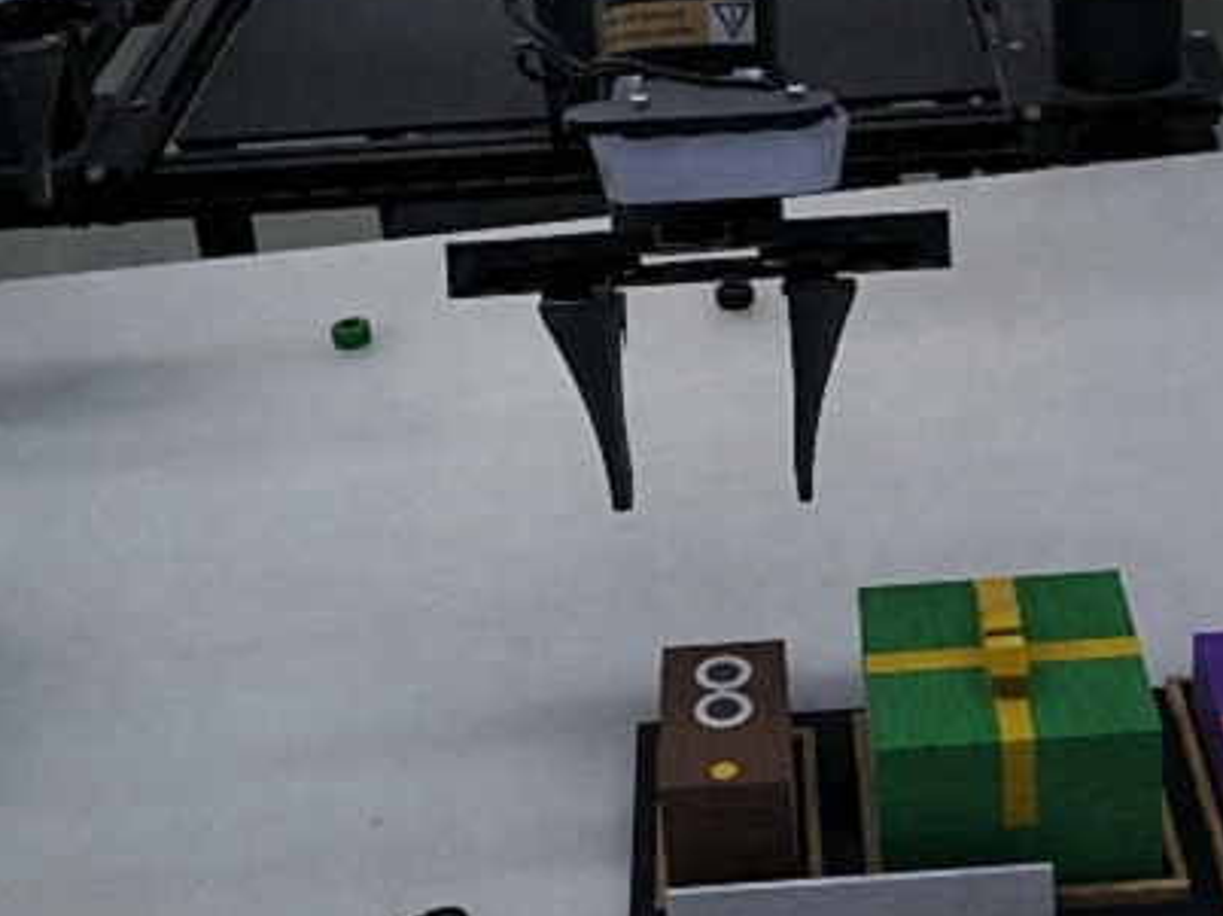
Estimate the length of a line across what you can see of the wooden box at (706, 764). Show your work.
Physical size: about 4.3 cm
Opposite edges: (657, 767), (793, 760)
Size in pixels = sqrt((793 - 657)^2 + (767 - 760)^2) = 136 px
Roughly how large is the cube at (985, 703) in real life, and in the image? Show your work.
Physical size: about 9.0 cm
Opposite edges: (867, 711), (1152, 692)
Size in pixels = sqrt((1152 - 867)^2 + (711 - 692)^2) = 286 px
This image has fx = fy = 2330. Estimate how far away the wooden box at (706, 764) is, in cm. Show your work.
Distance = focal length * physical size / size in pixels = 2330 * 4.3 / 136 = 73.7 cm
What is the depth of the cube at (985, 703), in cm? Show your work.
Distance = focal length * physical size / size in pixels = 2330 * 9.0 / 286 = 73.3 cm
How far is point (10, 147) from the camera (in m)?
1.24
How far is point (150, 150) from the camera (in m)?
1.35
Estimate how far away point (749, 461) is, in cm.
100.7
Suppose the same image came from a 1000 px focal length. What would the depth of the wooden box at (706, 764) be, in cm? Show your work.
Distance = focal length * physical size / size in pixels = 1000 * 4.3 / 136 = 31.6 cm
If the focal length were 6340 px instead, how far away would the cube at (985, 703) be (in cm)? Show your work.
Distance = focal length * physical size / size in pixels = 6340 * 9.0 / 286 = 199.5 cm
